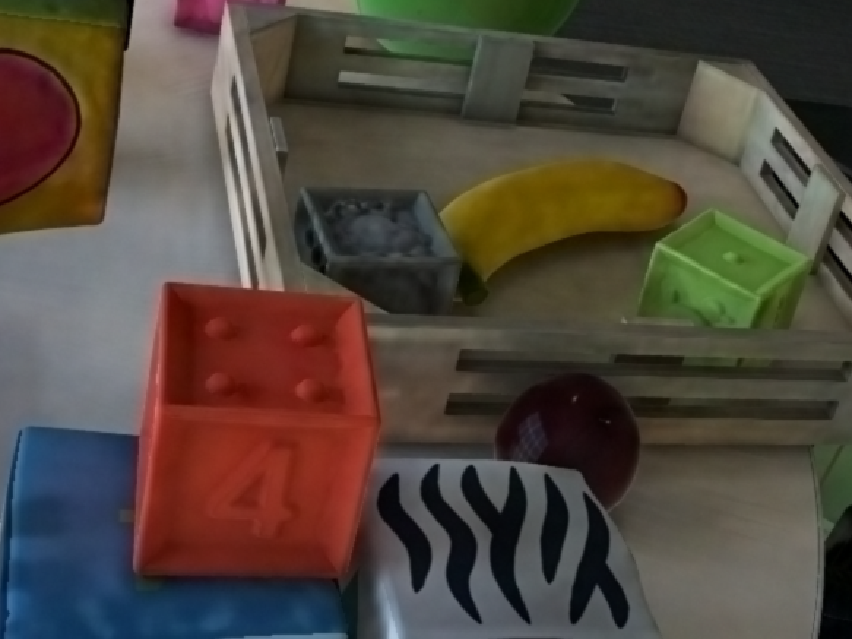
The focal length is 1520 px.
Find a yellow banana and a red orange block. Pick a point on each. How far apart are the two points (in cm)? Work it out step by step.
Yellow banana: pixel (582, 201), depth ≈ 72.2 cm
Red orange block: pixel (274, 461), depth ≈ 37.7 cm
Difference in the image plane ≈ 8.6 cm
Depth difference = 72.2 - 37.7 = 34.5 cm
Straight-line distance = √(difference in the image plane² + depth difference²) = √(8.6² + 34.5²) = 35.6 cm
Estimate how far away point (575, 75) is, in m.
0.849
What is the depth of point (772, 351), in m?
0.620
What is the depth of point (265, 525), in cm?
38.7
